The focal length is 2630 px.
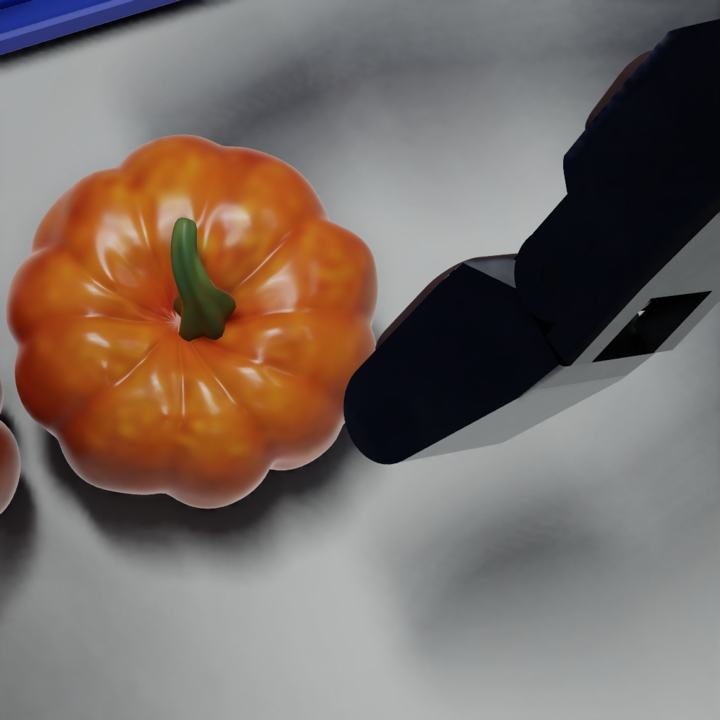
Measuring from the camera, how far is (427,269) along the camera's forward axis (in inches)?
24.93

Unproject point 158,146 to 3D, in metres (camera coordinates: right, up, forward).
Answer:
(-0.044, 0.047, 0.581)

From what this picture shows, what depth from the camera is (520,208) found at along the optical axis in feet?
2.094

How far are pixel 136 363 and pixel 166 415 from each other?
13 mm

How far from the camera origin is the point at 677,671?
60.1 centimetres

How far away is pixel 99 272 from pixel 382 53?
0.118m

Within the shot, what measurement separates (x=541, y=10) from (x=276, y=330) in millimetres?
136

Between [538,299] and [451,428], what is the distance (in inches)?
1.34

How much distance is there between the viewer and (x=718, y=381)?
624mm

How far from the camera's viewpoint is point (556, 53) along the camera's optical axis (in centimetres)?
65.1

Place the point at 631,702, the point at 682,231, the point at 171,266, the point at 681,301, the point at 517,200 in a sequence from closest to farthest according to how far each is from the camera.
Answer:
the point at 682,231, the point at 681,301, the point at 171,266, the point at 631,702, the point at 517,200

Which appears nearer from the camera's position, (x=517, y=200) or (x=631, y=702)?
(x=631, y=702)

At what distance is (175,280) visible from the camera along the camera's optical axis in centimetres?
55.5

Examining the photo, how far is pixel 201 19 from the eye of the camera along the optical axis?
65.5 cm

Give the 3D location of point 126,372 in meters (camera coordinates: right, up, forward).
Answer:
(-0.050, -0.003, 0.566)

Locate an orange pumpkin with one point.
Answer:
[137,358]

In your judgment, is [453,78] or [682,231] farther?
[453,78]

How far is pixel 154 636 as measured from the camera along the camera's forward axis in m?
0.604
